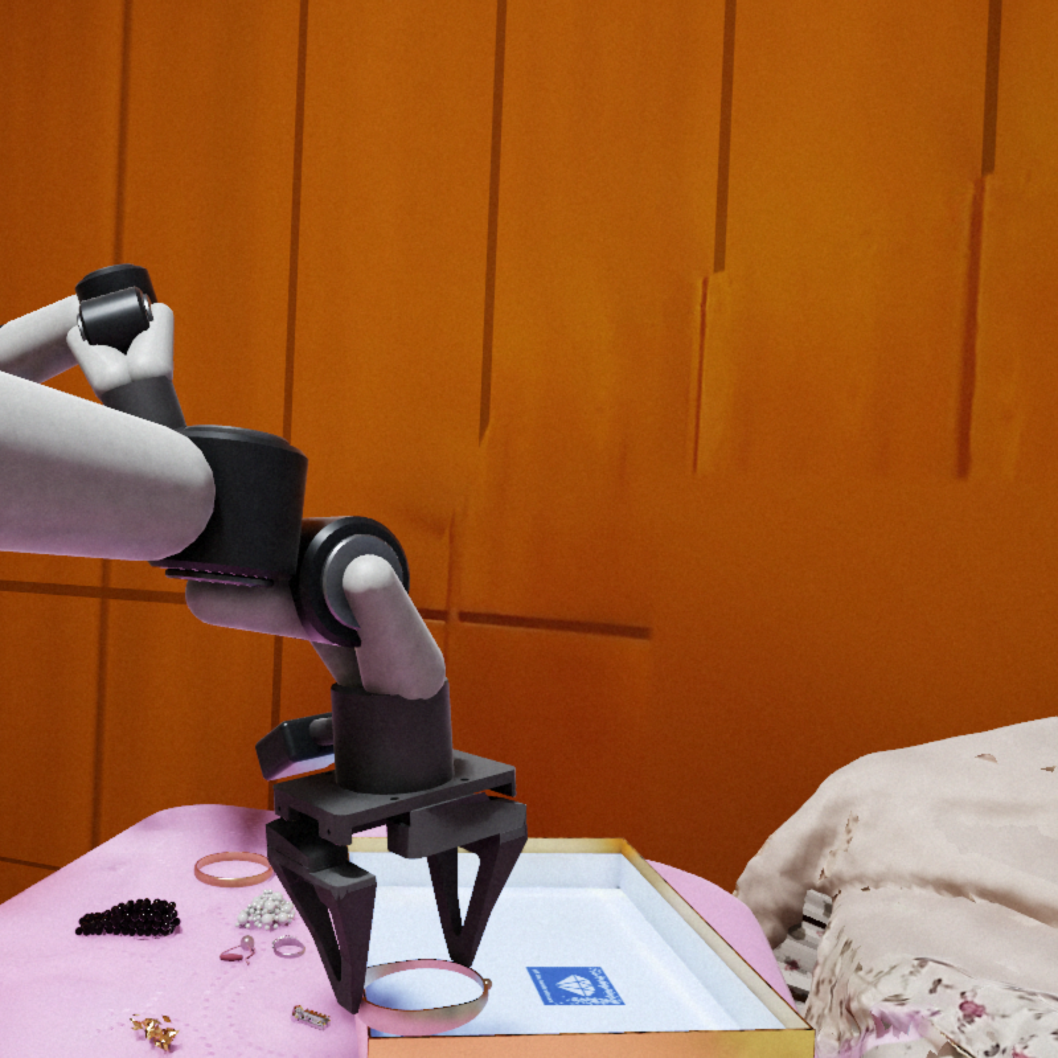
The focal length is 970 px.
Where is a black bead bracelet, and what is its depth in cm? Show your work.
Pixel: (136, 919)
Edge pixels: (82, 916), (179, 918)
Apparent size = √((179 - 82)² + (918 - 916)²) = 97 px
Physical size ≈ 7.3 cm
Distance from the camera = focal length × physical size / apparent size = 970 × 7.3 / 97 = 73.0 cm
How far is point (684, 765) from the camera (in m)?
1.67
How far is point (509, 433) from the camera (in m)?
1.77
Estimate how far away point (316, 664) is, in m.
1.89
